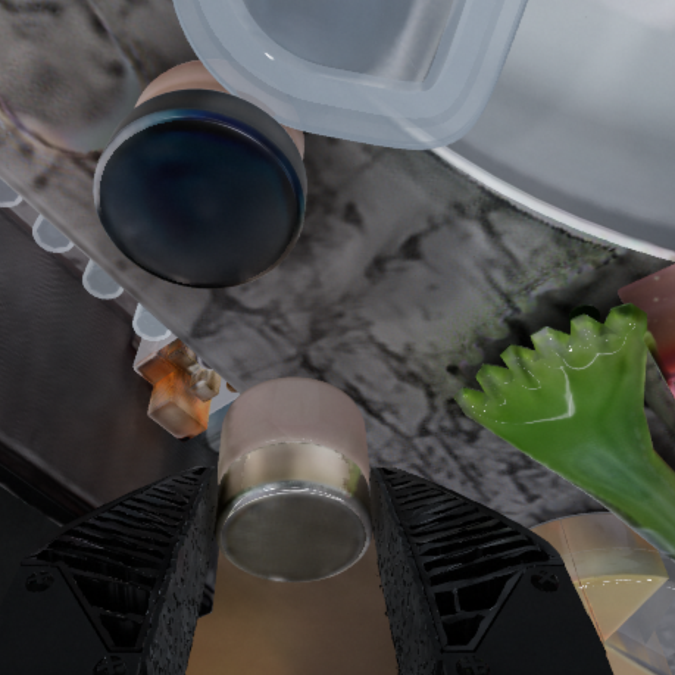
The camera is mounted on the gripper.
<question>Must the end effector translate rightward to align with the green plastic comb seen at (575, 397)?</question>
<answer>Yes.</answer>
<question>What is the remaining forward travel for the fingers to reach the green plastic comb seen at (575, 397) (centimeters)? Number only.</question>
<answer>3.8</answer>
